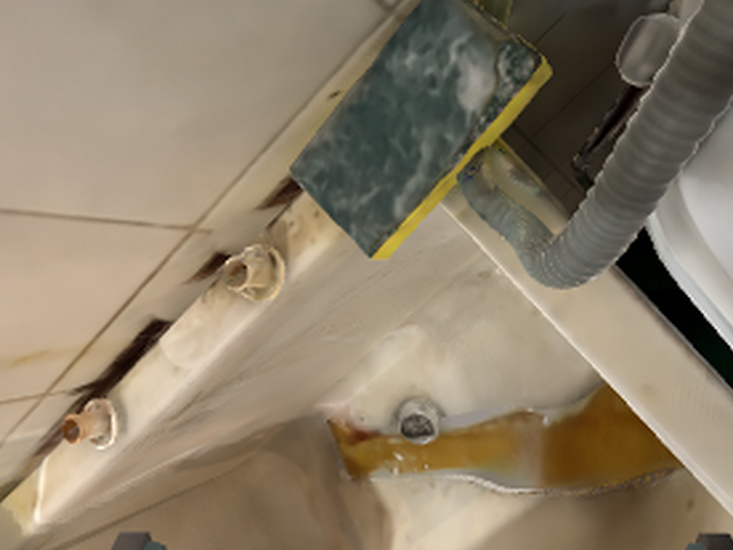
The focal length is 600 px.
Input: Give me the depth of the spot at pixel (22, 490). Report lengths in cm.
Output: 44.1 centimeters
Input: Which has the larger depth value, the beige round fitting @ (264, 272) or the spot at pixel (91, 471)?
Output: the spot at pixel (91, 471)
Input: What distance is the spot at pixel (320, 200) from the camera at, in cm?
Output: 29.9 centimeters
